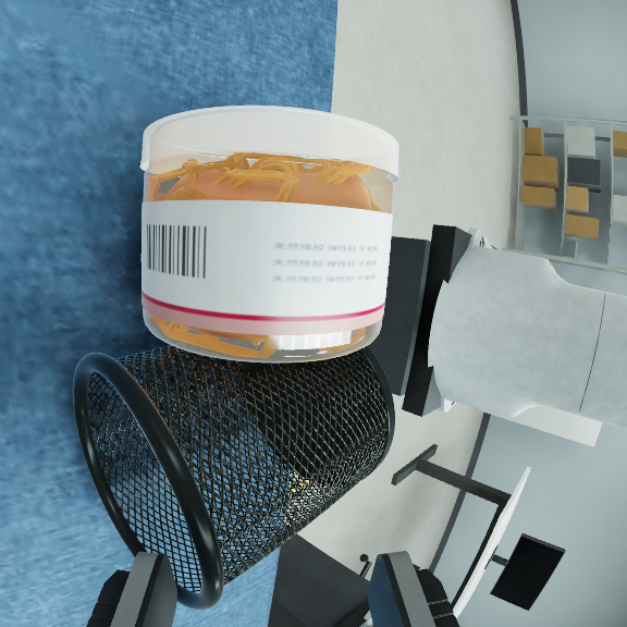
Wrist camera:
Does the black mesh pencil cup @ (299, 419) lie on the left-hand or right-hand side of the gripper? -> right
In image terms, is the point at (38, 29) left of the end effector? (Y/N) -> Y
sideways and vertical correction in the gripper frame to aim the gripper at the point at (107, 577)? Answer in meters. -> 0.085 meters left, 0.087 meters down
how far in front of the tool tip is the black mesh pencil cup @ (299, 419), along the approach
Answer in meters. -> 0.099 meters
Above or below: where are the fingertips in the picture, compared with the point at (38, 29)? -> below
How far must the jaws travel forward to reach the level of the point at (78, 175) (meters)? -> 0.073 meters
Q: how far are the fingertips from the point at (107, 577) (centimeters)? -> 13.6 centimeters
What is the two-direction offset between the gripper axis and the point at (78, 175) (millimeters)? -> 70 millimeters left, 102 millimeters up
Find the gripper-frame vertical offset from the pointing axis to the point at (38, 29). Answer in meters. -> 0.159 meters up
